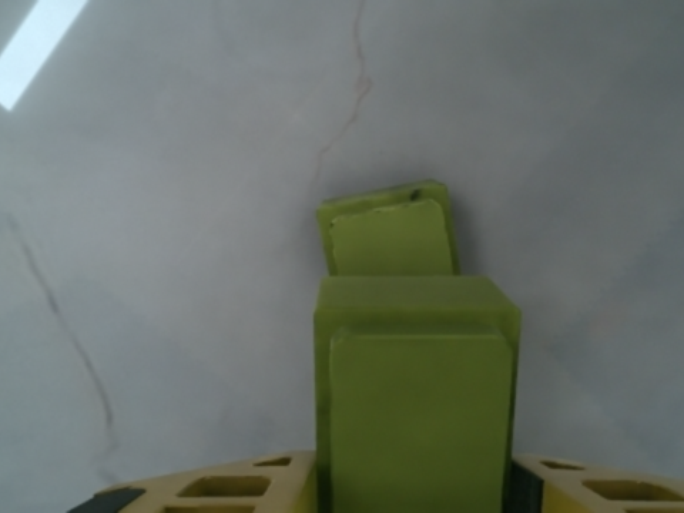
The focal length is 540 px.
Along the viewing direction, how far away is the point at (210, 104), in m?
0.144 metres
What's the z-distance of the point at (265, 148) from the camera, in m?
0.146 metres
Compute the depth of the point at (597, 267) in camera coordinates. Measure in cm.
15.1 centimetres
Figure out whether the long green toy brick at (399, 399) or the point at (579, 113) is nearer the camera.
The long green toy brick at (399, 399)
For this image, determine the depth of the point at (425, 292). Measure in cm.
9.0 centimetres
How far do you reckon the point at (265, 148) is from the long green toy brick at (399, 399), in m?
0.088 metres
